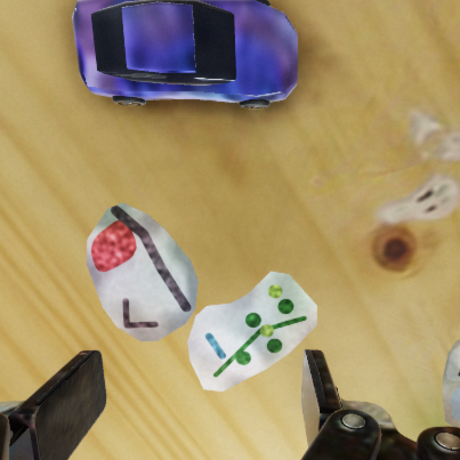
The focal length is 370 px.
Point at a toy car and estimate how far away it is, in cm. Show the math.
Pixel: (135, 29)
Endpoints: (75, 47), (297, 53)
Apparent span = sqrt((297 - 75)**2 + (53 - 47)**2) = 222 px
True span ~ 7.5 cm
Depth = focal length * true span / apparent span = 370 * 7.5 / 222 = 12.5 cm
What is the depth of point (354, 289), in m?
0.163
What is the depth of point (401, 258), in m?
0.160
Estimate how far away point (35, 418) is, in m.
0.090
